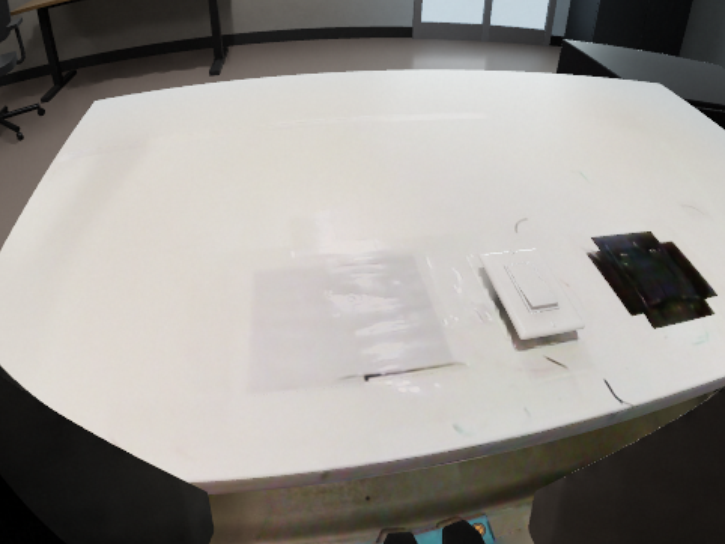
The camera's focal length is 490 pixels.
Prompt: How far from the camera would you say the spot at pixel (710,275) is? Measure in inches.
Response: 19.8

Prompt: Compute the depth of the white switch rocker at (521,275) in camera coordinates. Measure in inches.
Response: 17.9

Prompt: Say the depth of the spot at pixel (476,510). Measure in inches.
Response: 40.4

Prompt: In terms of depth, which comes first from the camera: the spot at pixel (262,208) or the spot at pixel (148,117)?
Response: spot at pixel (262,208)

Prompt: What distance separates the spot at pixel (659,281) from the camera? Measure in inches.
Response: 19.4

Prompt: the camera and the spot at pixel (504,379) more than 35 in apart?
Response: No

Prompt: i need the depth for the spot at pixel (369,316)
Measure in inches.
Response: 17.8

